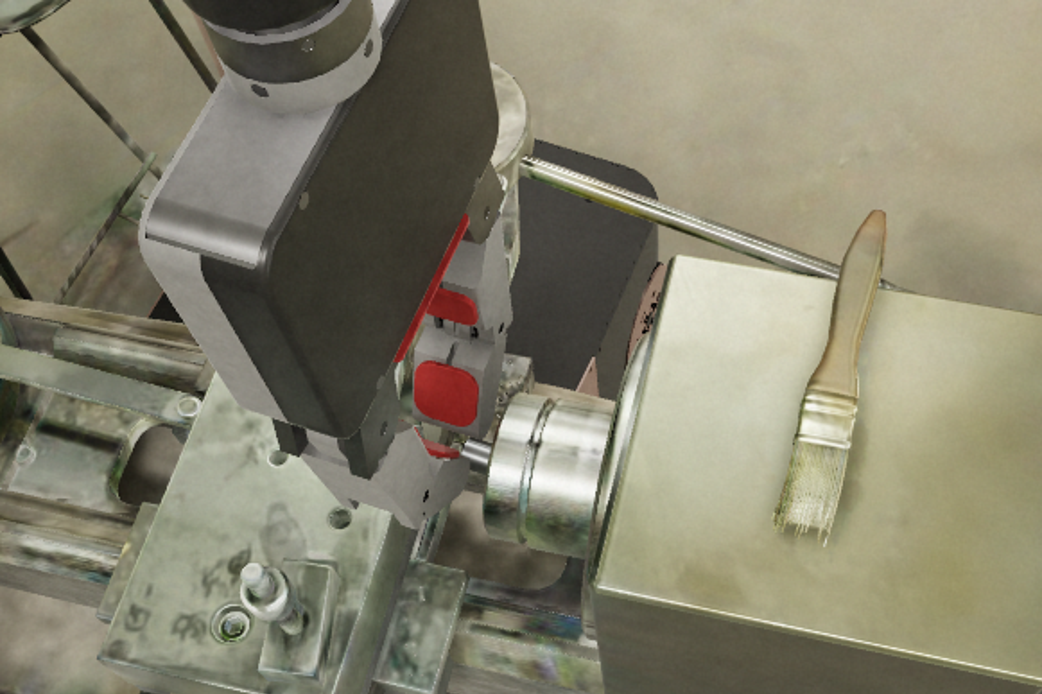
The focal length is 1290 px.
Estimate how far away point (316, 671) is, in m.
0.566
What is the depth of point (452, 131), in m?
0.448
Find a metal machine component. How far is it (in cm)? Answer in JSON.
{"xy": [237, 612], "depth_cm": 59.9}
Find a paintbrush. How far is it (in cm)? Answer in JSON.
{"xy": [834, 420], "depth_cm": 50.2}
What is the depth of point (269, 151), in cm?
36.0
